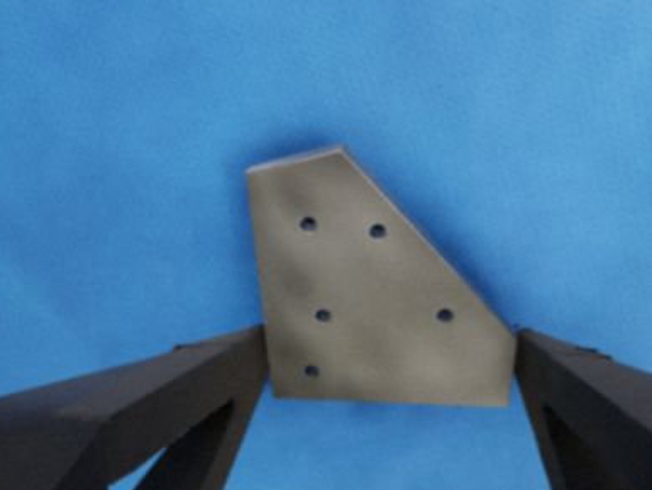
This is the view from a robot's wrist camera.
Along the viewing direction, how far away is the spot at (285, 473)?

I'd estimate 0.205 m.

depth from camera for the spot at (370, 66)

Looks like 0.142 m.

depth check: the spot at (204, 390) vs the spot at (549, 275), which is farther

The farther one is the spot at (549, 275).

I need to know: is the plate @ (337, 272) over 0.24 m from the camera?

No

